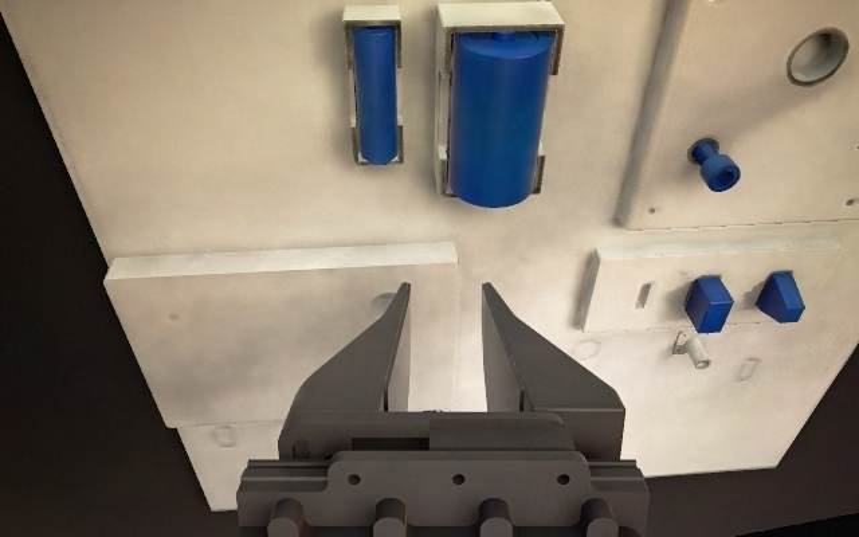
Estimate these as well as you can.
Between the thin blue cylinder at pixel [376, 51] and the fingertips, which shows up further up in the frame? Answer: The thin blue cylinder at pixel [376, 51]
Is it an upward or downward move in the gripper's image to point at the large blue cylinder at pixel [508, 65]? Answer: Up
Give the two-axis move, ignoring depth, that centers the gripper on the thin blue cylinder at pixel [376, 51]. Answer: Left 2.3 centimeters, then up 7.8 centimeters
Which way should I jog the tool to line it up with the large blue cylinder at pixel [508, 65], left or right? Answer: Right
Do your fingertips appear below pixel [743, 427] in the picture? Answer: No
